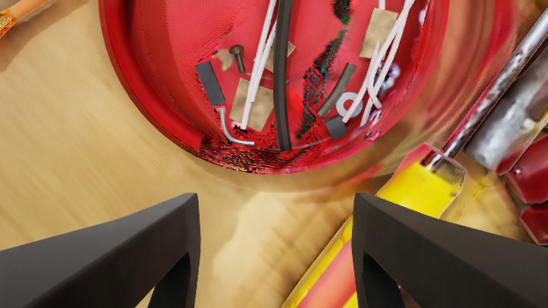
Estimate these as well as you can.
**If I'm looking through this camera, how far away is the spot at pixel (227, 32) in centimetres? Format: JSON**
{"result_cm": 19.1}

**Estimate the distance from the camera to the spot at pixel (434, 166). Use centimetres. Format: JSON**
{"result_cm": 18.4}

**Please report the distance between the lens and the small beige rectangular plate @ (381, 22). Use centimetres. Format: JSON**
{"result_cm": 18.5}

